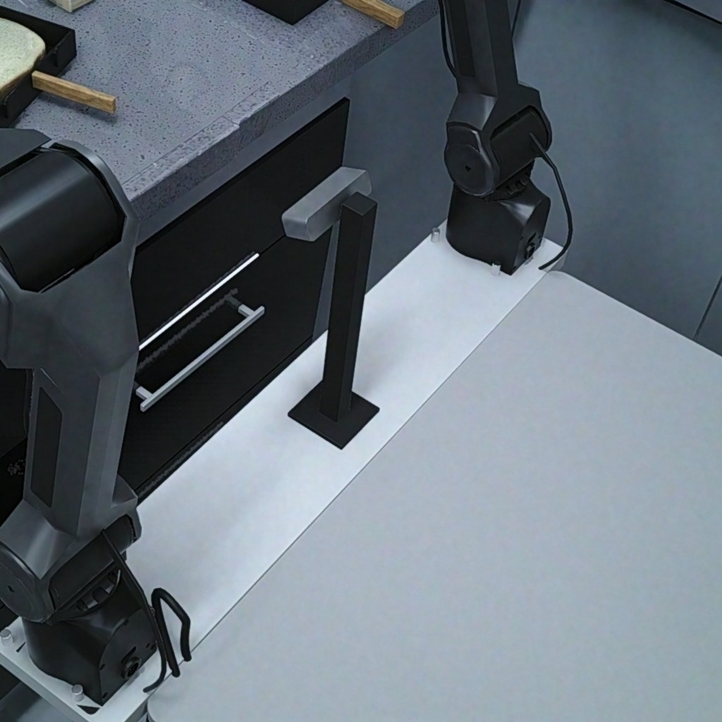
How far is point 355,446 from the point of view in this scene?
1114mm

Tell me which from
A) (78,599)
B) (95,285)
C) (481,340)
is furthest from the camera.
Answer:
(481,340)

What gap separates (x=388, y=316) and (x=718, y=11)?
61.6 centimetres

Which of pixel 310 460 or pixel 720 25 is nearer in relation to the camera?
pixel 310 460

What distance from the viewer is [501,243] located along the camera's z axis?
1.256 meters

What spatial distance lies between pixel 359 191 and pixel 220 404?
0.674 m

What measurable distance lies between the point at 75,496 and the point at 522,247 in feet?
2.003

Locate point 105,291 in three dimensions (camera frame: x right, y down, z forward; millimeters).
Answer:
(-134, -36, 676)

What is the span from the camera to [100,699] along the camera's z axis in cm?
92.6

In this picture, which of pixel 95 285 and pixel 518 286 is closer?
pixel 95 285

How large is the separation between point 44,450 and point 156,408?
690mm

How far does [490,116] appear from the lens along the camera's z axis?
46.00 inches

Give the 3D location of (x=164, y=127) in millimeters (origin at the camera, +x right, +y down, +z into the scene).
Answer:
(-186, -222, 1222)

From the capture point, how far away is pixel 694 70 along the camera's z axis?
164.6 cm

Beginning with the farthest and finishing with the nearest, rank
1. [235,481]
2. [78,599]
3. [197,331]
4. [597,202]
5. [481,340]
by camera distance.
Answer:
[597,202] > [197,331] > [481,340] > [235,481] > [78,599]

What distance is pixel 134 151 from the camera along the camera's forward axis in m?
1.194

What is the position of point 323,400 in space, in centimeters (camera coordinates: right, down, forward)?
(-3.2, 3.4, 111.6)

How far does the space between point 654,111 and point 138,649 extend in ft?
3.605

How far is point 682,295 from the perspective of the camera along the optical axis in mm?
1878

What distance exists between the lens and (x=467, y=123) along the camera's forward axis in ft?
3.845

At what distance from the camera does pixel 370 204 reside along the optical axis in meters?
0.955

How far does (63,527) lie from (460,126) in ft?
1.834
